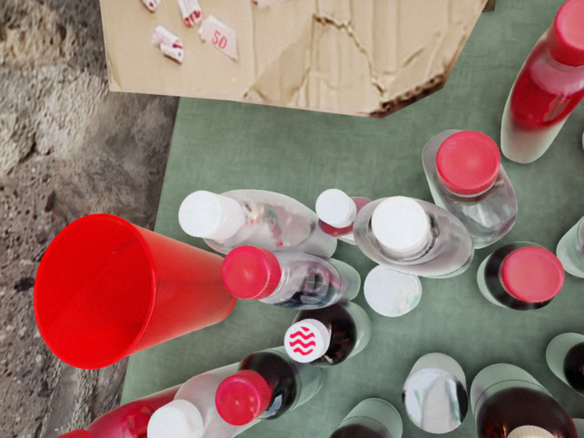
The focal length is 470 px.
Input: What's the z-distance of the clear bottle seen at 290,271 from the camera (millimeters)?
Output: 294 millimeters.
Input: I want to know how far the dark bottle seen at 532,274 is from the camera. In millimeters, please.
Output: 254 millimeters.
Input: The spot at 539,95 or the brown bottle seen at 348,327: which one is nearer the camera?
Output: The spot at 539,95.
